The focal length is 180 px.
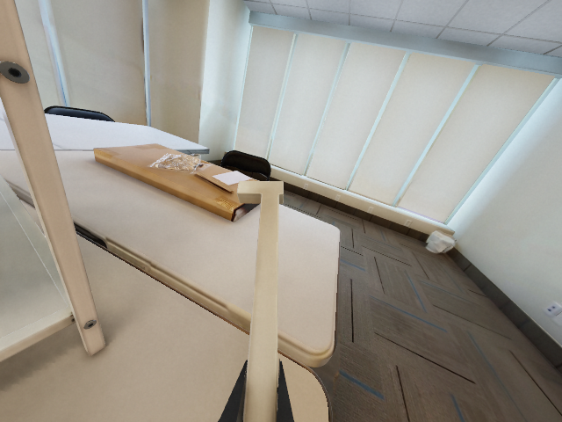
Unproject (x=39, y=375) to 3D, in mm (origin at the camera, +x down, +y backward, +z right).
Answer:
(194, -207, -284)

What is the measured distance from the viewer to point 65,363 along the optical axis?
0.725ft

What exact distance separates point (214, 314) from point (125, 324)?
0.131m

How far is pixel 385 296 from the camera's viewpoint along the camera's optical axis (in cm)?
160.4

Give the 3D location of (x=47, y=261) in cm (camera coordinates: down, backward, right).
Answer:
(7.4, -25.6, -34.0)

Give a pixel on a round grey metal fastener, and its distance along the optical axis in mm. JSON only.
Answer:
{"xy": [6, 66], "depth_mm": 106}

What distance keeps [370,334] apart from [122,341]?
1452 millimetres

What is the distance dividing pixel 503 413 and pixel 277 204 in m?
1.917

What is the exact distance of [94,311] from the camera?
0.211 m

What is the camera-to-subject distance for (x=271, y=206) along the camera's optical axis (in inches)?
5.91

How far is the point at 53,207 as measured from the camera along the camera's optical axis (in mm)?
147

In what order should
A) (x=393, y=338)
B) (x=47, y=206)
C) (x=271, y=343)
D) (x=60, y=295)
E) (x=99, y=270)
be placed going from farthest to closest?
1. (x=393, y=338)
2. (x=99, y=270)
3. (x=60, y=295)
4. (x=47, y=206)
5. (x=271, y=343)

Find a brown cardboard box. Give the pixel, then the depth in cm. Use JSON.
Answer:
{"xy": [120, 160], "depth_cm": 70.9}

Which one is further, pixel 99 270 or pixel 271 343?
pixel 99 270

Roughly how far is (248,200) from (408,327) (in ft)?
5.966

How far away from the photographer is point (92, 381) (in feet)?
0.704

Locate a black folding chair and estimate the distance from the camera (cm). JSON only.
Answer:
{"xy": [248, 164], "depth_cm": 157.6}

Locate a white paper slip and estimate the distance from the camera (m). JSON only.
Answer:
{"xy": [233, 180], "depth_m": 0.792}

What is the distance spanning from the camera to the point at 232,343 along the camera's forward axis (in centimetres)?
29.0

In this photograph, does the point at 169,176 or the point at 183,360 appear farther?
the point at 169,176

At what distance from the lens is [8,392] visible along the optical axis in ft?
0.628
